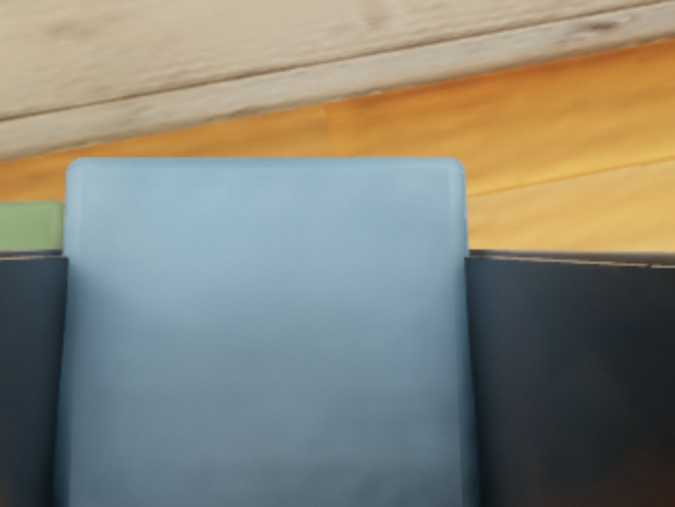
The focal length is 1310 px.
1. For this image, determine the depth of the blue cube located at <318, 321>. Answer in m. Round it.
0.09
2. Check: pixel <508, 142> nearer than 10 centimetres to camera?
nope
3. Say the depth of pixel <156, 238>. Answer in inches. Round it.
4
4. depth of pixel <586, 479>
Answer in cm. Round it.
6
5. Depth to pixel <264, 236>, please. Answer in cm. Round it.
9
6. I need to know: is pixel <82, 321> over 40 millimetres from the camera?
yep
